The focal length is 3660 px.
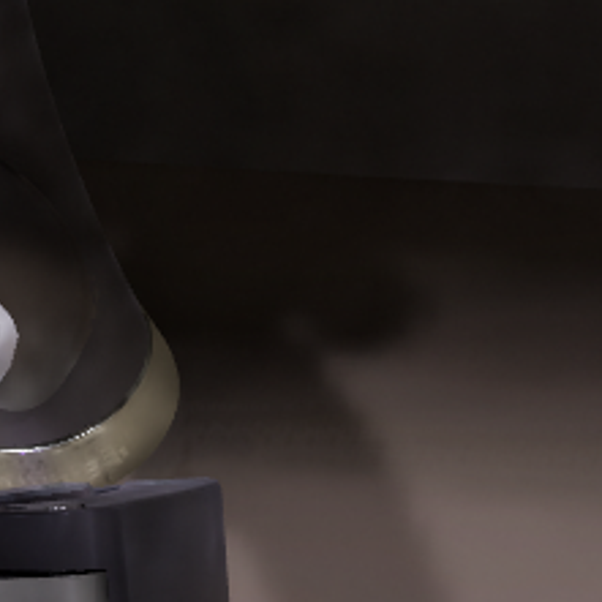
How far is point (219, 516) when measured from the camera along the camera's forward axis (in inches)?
20.40

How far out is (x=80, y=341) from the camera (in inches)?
31.15

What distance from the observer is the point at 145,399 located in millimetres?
817

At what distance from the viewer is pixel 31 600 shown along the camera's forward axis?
472 mm

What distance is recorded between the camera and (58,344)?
30.61 inches
